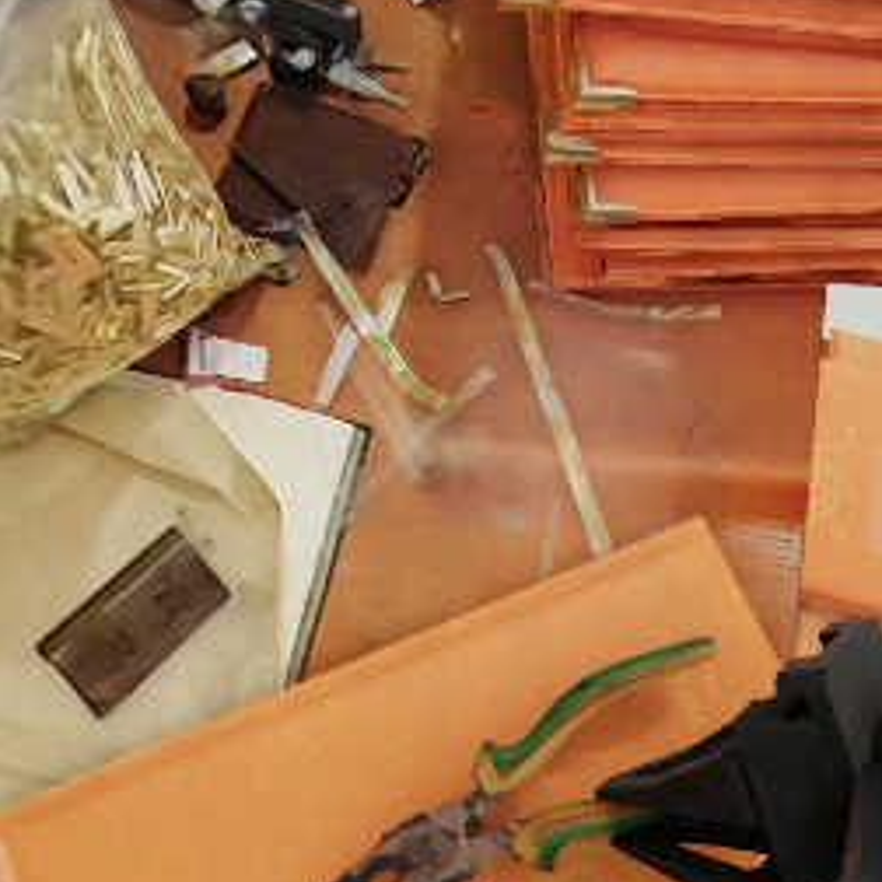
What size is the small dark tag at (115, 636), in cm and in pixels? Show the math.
Real size ~ 7.9 cm
Endpoints: (66, 684), (201, 556)
Size in the image = sqrt((201 - 66)**2 + (684 - 556)**2) = 186 px
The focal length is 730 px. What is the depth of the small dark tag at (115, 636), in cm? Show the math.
Depth = focal length * real size / size in the image = 730 * 7.9 / 186 = 31.0 cm
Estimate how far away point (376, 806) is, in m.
0.30
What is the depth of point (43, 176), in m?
0.26
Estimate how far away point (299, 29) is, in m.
0.41
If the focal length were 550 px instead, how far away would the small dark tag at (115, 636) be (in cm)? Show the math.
Depth = focal length * real size / size in the image = 550 * 7.9 / 186 = 23.4 cm
